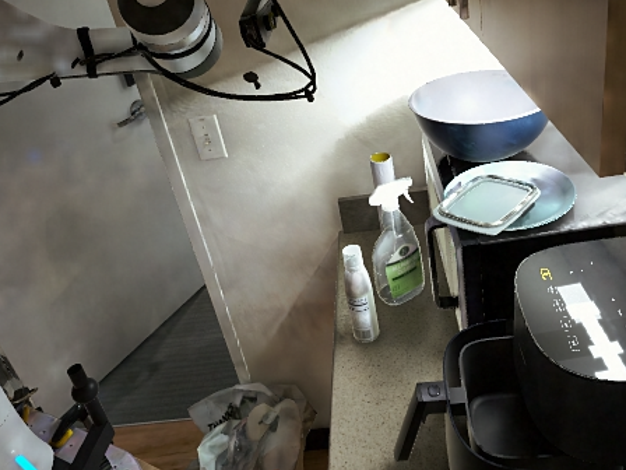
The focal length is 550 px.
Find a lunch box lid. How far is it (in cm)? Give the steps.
Location: (467, 209)
Edges: (445, 193), (528, 213)
Size in the image = √((528 − 445)² + (213 − 193)²) = 85 px
Actual size ≈ 14.5 cm
Depth = focal length × actual size / size in the image = 550 × 14.5 / 85 = 93.8 cm
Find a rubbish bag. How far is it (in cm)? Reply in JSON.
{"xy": [256, 458], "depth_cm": 141.8}
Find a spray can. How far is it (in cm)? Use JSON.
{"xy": [359, 287], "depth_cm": 103.5}
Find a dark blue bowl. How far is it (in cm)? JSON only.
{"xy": [470, 104], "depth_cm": 123.3}
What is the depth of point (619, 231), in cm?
87.4
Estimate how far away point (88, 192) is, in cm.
214.5
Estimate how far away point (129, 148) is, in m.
2.288
